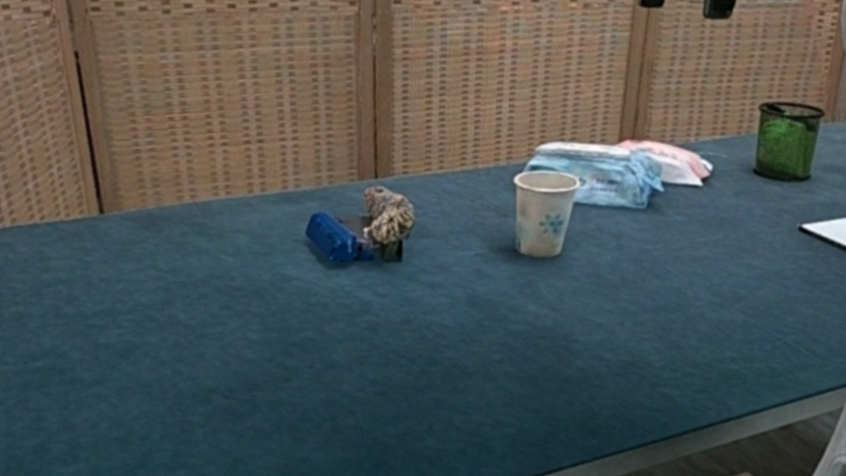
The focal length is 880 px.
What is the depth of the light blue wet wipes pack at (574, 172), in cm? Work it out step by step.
Physical span ≈ 18.0 cm
Edges: (525, 168), (659, 179)
Apparent span = √((659 − 525)² + (179 − 168)²) = 134 px
Distance = focal length × physical span ÷ apparent span = 880 × 18.0 ÷ 134 = 118.2 cm
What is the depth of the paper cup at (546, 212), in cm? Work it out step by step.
Physical span ≈ 10.1 cm
Edges: (546, 171), (546, 256)
Apparent span = 256 − 171 = 85 px
Distance = focal length × physical span ÷ apparent span = 880 × 10.1 ÷ 85 = 104.6 cm
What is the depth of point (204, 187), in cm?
153.3
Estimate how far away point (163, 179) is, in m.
1.495
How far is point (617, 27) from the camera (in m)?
1.604
